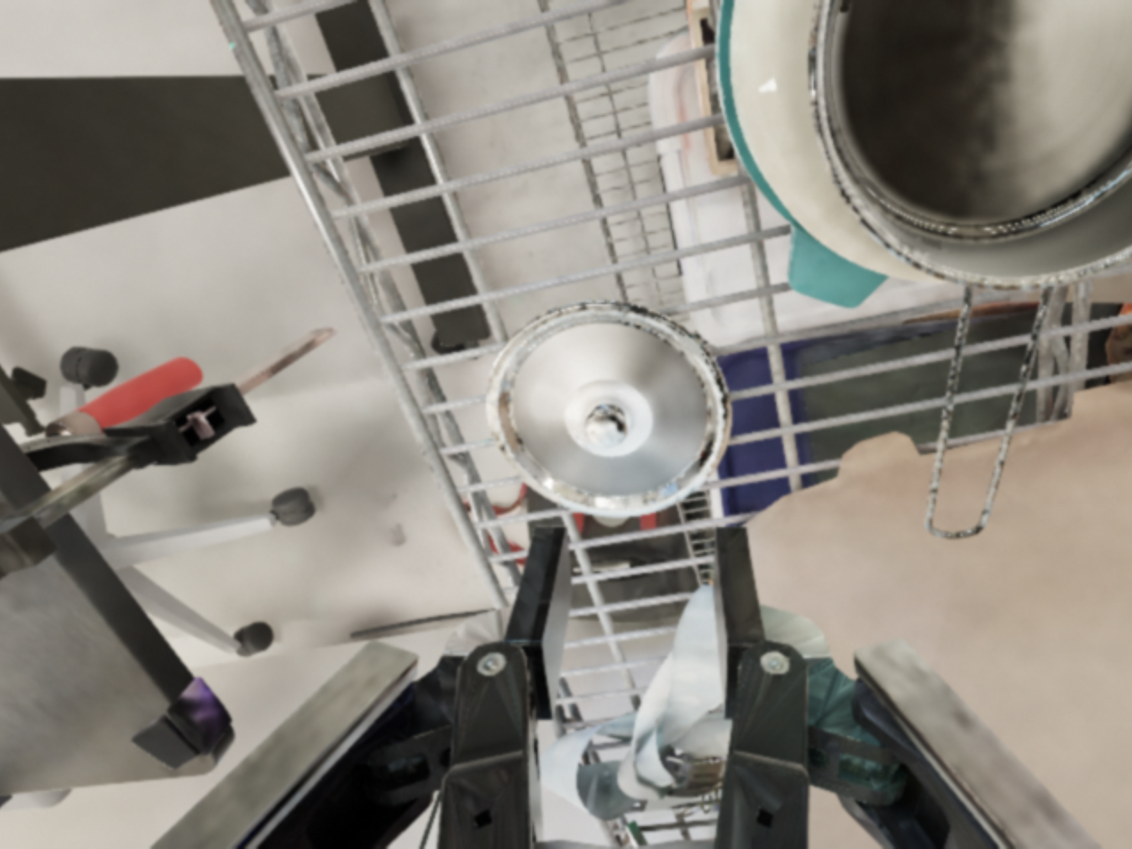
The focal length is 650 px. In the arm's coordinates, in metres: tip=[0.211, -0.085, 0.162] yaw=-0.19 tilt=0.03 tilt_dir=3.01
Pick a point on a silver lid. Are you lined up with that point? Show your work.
Silver lid: at (627, 405)
Where the gripper would land: (658, 379)
Gap right in the image ≈ -0.013 m
Gap up in the image ≈ -0.012 m
Image right, in the arm's axes = (cos(yaw), sin(yaw)) = (cos(-0.19), sin(-0.19)) = (0.982, -0.189)
Image up, in the arm's axes = (-sin(yaw), cos(yaw)) = (0.189, 0.982)
Move = gap right * image right + gap up * image up = -0.013 * (0.982, -0.189) + (-0.012) * (0.189, 0.982) = (-0.015, -0.009) m
Goal = tip + move = (0.211, -0.085) + (-0.015, -0.009) = (0.196, -0.094) m
Length of the move = sqrt((-0.015)^2 + (-0.009)^2) = 0.017 m
Lined up (within 0.02 m)? 0.017 < 0.02, so yes
